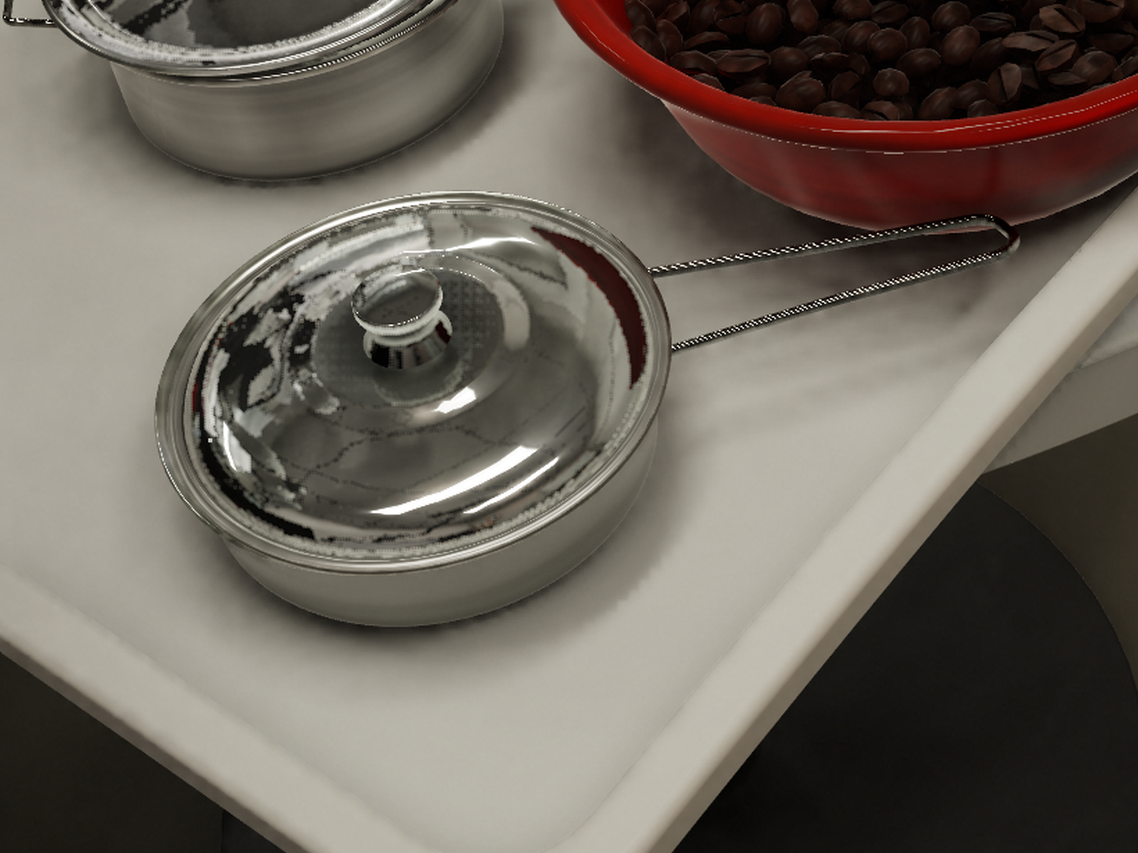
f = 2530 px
How wide is the lidded metal cookware located at (x=523, y=318) from the gripper's point of view? In metres, please. Reply in plain English. -> It measures about 0.094 m.
how far is the steel lidded container located at (x=398, y=81) from the lidded metal cookware located at (x=523, y=318) in real life
In metres, please. Reply in plain English. -> approx 0.100 m
